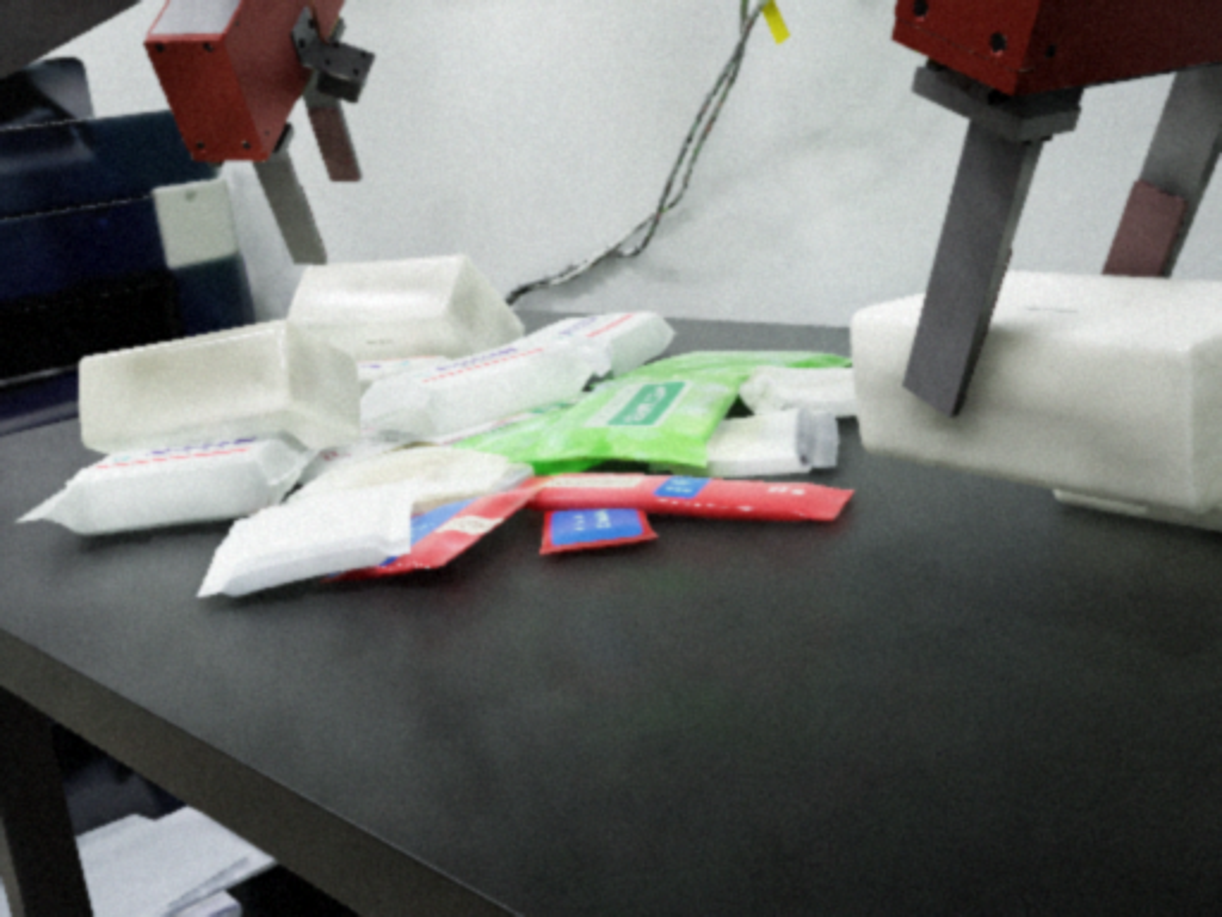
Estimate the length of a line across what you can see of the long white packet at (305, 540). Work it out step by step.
Physical span ~ 8.8 cm
Edge pixels: (212, 561), (410, 517)
Apparent span = sqrt((410 - 212)**2 + (561 - 517)**2) = 203 px
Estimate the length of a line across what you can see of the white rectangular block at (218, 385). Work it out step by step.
Physical span ~ 14.2 cm
Edge pixels: (78, 389), (357, 383)
Apparent span = sqrt((357 - 78)**2 + (389 - 383)**2) = 279 px
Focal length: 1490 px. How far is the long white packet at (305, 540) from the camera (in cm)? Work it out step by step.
Distance = focal length * physical span / apparent span = 1490 * 8.8 / 203 = 64.6 cm
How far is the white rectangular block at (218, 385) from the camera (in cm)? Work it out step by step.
Distance = focal length * physical span / apparent span = 1490 * 14.2 / 279 = 75.8 cm
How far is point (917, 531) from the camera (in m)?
0.57
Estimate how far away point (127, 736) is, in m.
0.52
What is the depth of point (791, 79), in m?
1.00
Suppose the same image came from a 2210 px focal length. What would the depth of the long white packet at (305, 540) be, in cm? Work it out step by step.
Distance = focal length * physical span / apparent span = 2210 * 8.8 / 203 = 95.8 cm
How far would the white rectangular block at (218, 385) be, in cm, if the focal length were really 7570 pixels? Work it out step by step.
Distance = focal length * physical span / apparent span = 7570 * 14.2 / 279 = 385.3 cm
